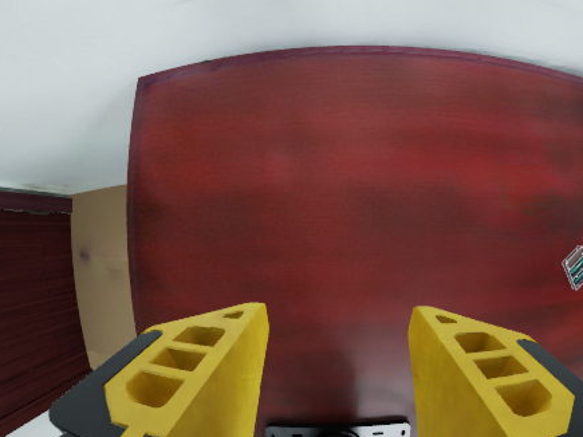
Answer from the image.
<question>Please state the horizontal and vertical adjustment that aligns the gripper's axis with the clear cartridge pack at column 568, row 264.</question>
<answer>It's 33.8 cm to the right and 14.2 cm down.</answer>
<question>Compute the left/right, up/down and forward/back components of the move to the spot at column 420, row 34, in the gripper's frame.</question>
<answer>Measured from the fingertips in the tool frame, the spot at column 420, row 34 lies 10.9 cm to the right, 12.9 cm up and 36.3 cm forward.</answer>
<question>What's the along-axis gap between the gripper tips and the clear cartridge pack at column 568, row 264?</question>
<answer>That'd be 21.8 cm.</answer>
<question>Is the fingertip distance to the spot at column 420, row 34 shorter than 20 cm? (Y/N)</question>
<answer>N</answer>
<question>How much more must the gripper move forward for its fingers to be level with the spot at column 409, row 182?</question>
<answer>27.3 cm or so.</answer>
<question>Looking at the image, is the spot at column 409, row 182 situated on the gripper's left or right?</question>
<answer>Right, judging by the image.</answer>
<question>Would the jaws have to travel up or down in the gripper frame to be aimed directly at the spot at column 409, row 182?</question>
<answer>In the gripper's own frame, pointing straight at the spot at column 409, row 182 requires the gripper to move down.</answer>
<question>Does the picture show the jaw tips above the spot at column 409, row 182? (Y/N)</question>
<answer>N.</answer>
